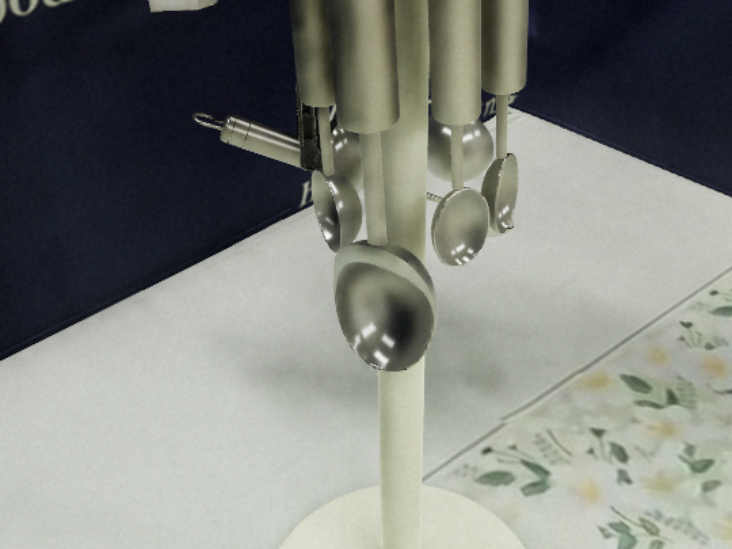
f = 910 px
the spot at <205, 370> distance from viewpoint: 62.2 centimeters.
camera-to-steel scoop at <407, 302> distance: 34.0 centimeters.
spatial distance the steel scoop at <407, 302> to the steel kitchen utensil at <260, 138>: 16.0 centimeters.
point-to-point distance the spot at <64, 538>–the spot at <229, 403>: 12.9 centimeters.
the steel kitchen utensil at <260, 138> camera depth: 46.1 centimeters.
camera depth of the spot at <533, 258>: 70.3 centimeters.
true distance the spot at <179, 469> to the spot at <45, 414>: 10.9 centimeters.
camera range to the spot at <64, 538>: 51.9 centimeters.
